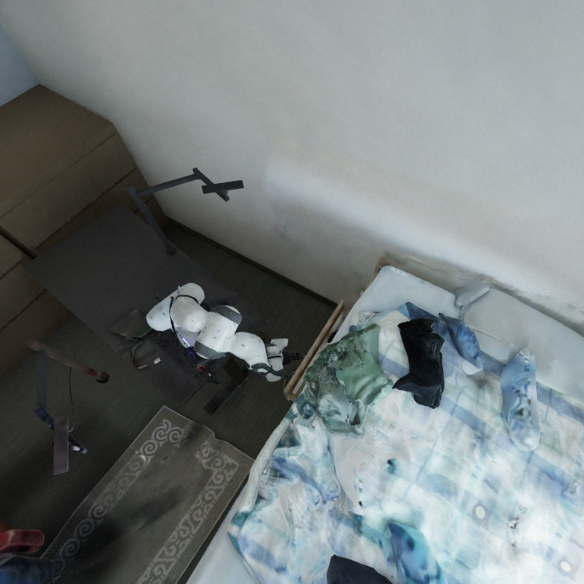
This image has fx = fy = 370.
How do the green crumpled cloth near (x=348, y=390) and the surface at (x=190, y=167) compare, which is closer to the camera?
green crumpled cloth near (x=348, y=390)
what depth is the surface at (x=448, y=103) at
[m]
1.16
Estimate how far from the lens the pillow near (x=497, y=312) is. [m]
1.57
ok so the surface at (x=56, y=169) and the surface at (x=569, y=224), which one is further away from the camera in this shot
surface at (x=56, y=169)
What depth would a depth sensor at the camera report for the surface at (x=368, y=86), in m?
1.31
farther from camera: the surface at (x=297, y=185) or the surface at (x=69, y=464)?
surface at (x=69, y=464)
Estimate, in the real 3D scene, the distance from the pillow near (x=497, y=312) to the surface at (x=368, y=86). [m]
1.09
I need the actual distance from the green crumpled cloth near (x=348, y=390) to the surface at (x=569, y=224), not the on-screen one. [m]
1.06
